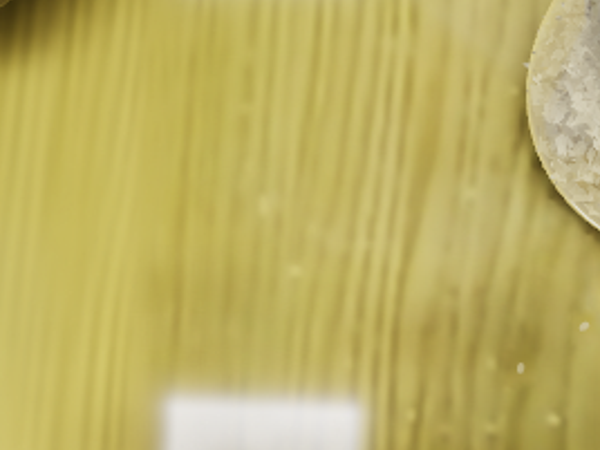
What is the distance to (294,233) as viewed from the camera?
9.24 inches

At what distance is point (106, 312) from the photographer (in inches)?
9.14

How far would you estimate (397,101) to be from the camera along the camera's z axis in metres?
0.241

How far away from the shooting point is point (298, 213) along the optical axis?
0.773 feet

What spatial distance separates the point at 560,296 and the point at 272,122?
9.0cm

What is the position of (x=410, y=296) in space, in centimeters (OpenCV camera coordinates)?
(2.9, 1.9, 23.0)

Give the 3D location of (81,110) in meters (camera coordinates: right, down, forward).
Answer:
(-0.061, -0.032, 0.244)

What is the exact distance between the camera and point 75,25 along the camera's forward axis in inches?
9.79

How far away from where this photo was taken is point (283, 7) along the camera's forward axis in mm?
247

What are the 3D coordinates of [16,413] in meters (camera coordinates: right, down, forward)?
(-0.076, 0.051, 0.228)

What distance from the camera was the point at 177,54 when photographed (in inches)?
9.67

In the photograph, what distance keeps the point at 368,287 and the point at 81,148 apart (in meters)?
0.088

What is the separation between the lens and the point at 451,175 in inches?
9.30

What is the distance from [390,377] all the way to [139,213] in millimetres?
81

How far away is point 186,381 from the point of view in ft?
0.747

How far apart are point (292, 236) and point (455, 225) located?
1.72 inches
